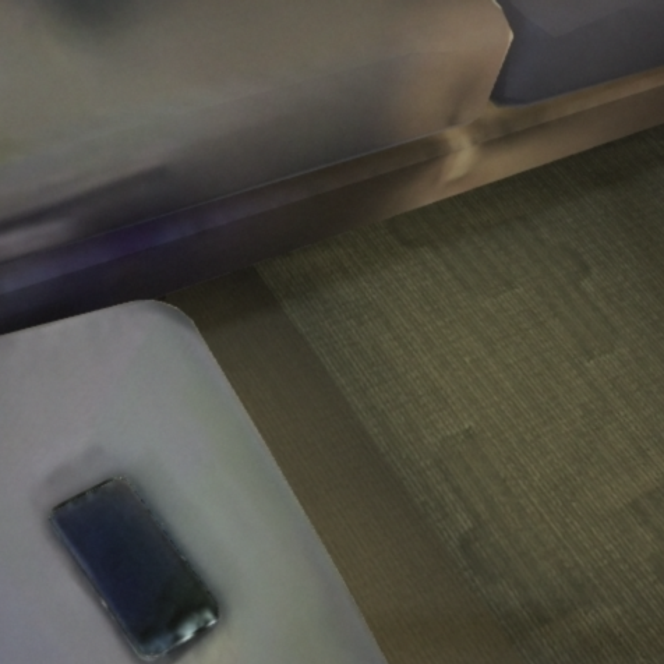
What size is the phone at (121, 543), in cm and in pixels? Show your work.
Physical size: about 16.0 cm
Opposite edges: (85, 490), (187, 642)
Size in pixels = sqrt((187 - 85)^2 + (642 - 490)^2) = 183 px
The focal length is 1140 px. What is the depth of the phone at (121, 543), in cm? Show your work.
Distance = focal length * physical size / size in pixels = 1140 * 16.0 / 183 = 99.7 cm
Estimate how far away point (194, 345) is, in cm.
111.3
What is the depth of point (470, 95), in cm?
150.4
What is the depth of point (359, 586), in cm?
144.6
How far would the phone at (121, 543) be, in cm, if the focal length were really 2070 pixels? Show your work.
Distance = focal length * physical size / size in pixels = 2070 * 16.0 / 183 = 181.0 cm
